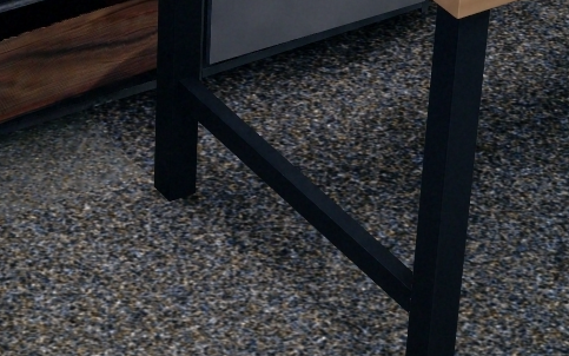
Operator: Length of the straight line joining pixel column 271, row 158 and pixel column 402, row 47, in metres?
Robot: Best guess: 0.54 meters.
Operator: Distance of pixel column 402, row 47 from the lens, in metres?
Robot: 3.32 meters, roughly.
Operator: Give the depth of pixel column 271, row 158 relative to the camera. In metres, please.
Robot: 2.83 meters or so.
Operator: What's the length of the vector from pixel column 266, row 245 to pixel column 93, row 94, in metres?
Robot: The distance is about 0.33 meters.
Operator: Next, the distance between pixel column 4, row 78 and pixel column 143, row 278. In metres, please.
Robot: Roughly 0.32 meters in a straight line.
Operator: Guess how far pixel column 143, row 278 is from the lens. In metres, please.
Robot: Looks like 2.91 meters.
